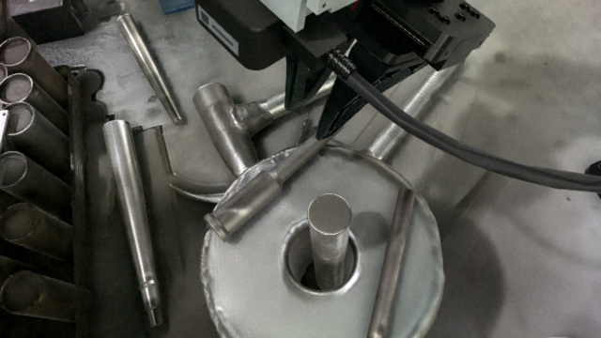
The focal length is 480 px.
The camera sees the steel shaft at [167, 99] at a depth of 0.569 m.
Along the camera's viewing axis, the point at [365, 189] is 0.319 m out.
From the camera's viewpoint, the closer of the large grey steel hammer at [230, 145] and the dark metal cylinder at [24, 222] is the dark metal cylinder.
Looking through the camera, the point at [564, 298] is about 0.473 m away.
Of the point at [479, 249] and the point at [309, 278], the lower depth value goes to the point at [309, 278].
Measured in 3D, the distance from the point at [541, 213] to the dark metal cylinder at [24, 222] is 0.515 m.
